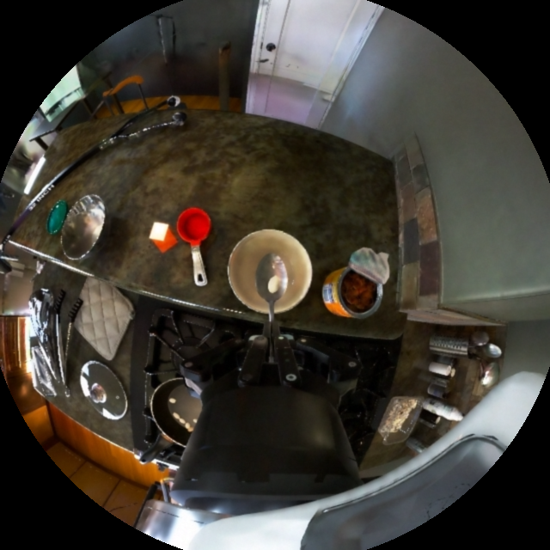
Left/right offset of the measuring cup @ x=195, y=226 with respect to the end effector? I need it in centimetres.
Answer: Should be 13.0 centimetres to the left.
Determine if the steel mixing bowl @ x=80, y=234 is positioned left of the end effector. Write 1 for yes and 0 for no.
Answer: 1
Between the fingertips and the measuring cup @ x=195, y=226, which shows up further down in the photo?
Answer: In the photo, the fingertips appear further down.
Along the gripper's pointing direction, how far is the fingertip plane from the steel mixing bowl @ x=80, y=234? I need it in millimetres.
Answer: 75 millimetres more.
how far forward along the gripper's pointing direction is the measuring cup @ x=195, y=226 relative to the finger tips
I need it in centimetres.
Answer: Approximately 12.5 centimetres.
